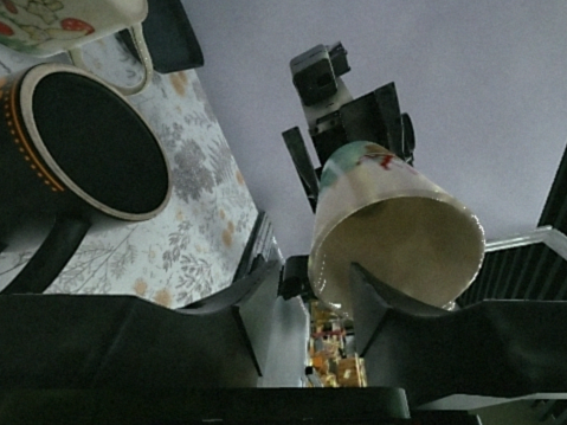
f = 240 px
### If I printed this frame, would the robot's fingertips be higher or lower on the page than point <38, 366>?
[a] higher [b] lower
a

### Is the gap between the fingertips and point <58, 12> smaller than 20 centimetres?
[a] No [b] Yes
a

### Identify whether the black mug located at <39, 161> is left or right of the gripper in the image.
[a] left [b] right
a

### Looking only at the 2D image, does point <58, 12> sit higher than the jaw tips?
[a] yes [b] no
a

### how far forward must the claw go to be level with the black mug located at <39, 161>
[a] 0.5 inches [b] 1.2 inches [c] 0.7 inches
b

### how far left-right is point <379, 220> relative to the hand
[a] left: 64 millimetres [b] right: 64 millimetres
b

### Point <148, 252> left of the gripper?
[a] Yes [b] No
a

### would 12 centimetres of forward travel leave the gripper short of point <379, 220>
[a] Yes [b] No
b

